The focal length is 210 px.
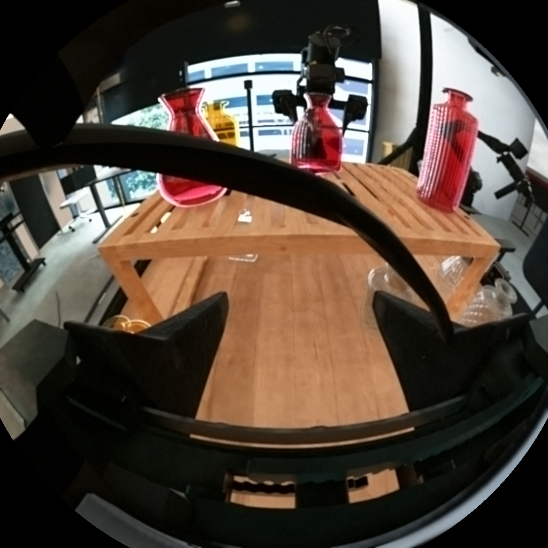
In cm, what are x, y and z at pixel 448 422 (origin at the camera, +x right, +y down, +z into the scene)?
(4.7, 4.0, 3.4)

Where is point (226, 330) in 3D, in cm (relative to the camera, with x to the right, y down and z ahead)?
(-6.5, 7.7, 27.7)

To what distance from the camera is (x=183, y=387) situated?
0.064 m

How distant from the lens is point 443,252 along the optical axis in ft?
0.467

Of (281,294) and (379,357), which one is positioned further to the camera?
(281,294)

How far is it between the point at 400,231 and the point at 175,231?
171 mm

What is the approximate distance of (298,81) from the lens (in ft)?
1.587

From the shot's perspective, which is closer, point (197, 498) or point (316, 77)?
point (197, 498)

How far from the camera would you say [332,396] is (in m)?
0.205

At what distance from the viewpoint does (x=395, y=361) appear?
81 millimetres

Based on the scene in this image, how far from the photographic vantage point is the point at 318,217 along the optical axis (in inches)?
6.28

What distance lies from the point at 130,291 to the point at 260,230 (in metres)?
0.146

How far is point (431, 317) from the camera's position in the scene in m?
0.067

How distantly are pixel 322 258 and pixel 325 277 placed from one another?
0.052 meters

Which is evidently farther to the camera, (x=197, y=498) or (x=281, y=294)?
(x=281, y=294)

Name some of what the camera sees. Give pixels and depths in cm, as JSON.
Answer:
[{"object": "wooden slatted shelf", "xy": [169, 242], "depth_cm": 14.0}, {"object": "red vase", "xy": [458, 139], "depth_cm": 11.6}]

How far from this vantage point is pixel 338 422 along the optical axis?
0.597 ft

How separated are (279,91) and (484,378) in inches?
18.07
